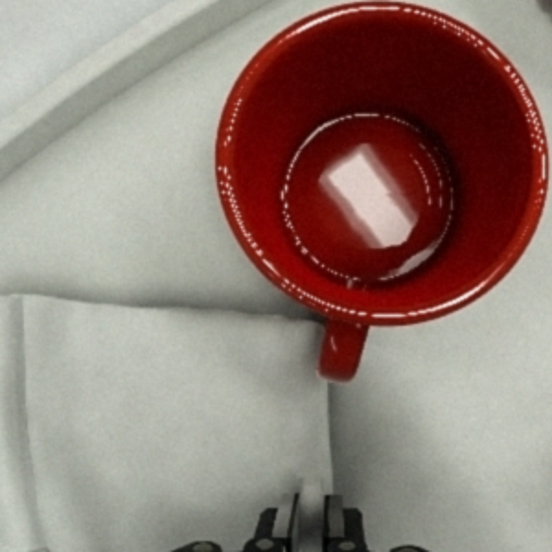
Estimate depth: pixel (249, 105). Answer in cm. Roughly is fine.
Around 14 cm.
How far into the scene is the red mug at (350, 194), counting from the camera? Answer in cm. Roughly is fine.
The camera is 21 cm from the red mug at (350, 194).
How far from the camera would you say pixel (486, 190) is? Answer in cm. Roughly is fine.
About 16 cm from the camera.
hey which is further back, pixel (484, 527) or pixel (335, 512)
Pixel (484, 527) is further.
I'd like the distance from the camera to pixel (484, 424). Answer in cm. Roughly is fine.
Looks like 20 cm.
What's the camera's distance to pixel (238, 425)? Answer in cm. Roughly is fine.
21 cm or so.
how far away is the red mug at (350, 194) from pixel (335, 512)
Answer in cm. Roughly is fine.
They're about 12 cm apart.
